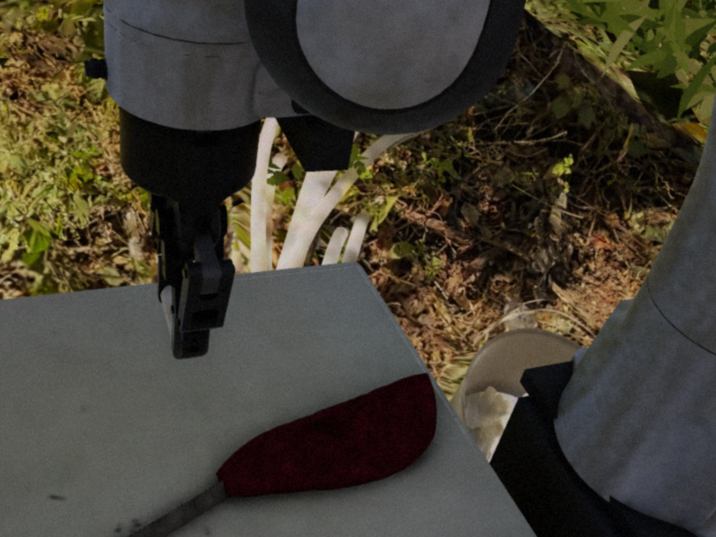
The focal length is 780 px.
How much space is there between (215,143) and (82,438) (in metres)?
0.232

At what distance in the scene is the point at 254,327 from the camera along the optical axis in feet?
2.022

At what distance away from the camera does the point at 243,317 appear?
0.623 metres

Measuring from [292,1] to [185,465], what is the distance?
0.341 m

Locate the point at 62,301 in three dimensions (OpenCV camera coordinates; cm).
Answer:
(-22.5, 2.5, 60.3)

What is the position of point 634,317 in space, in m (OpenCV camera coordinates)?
(0.182, 0.032, 0.507)

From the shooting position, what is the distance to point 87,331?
584 millimetres

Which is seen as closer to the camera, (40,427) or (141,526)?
(141,526)

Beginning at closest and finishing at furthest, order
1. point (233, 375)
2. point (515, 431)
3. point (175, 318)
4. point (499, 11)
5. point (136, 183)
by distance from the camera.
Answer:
point (499, 11), point (136, 183), point (175, 318), point (233, 375), point (515, 431)

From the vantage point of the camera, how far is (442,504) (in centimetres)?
51.8

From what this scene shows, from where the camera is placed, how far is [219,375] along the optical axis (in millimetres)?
572

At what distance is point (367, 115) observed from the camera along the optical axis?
0.938ft

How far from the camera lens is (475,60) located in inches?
10.79

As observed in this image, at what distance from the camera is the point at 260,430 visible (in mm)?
540

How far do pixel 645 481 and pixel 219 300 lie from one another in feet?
1.008

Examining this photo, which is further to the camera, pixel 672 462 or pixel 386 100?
pixel 672 462

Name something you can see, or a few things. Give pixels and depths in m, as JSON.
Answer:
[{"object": "cloth-wrapped hacksaw blade", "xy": [375, 449], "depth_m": 0.523}]

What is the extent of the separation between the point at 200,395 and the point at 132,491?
87 mm
